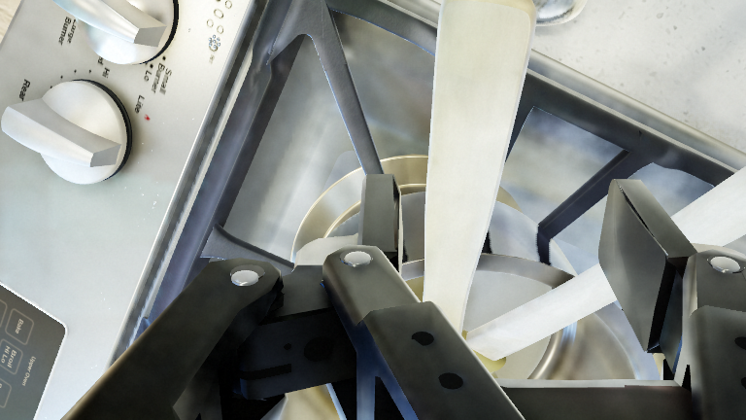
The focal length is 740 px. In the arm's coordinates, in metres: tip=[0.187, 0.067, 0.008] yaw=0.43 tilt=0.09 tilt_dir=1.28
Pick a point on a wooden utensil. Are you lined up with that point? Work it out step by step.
Wooden utensil: at (497, 65)
Going straight down, the gripper lands at: (460, 146)
Gap right in the picture ≈ 0.006 m
Gap up in the picture ≈ 0.027 m
Picture right, in the arm's axes = (cos(yaw), sin(yaw)) = (cos(0.43), sin(0.43)) = (0.909, 0.417)
Picture up, in the arm's axes = (-sin(yaw), cos(yaw)) = (-0.417, 0.909)
Move = gap right · picture right + gap up · picture up = 0.006 · (0.909, 0.417) + 0.027 · (-0.417, 0.909) = (-0.006, 0.027) m
Goal = tip + move = (0.187, 0.067) + (-0.006, 0.027) = (0.181, 0.094) m
Length of the move = √((-0.006)² + 0.027²) = 0.028 m
Lined up (within 0.02 m)? 0.028 ≥ 0.02, so no
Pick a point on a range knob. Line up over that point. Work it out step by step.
Range knob: at (84, 116)
Going straight down, the gripper lands at: (460, 146)
Gap right in the picture ≈ -0.162 m
Gap up in the picture ≈ -0.031 m (measured parallel to the ground, though from here the point appears above the landing spot)
Picture right, in the arm's axes = (cos(yaw), sin(yaw)) = (cos(0.43), sin(0.43)) = (0.909, 0.417)
Picture up, in the arm's axes = (-sin(yaw), cos(yaw)) = (-0.417, 0.909)
Move = gap right · picture right + gap up · picture up = -0.162 · (0.909, 0.417) + (-0.031) · (-0.417, 0.909) = (-0.134, -0.096) m
Goal = tip + move = (0.187, 0.067) + (-0.134, -0.096) = (0.053, -0.029) m
Length of the move = √((-0.134)² + (-0.096)²) = 0.165 m
Lined up before the move (within 0.02 m)? 0.165 ≥ 0.02, so no
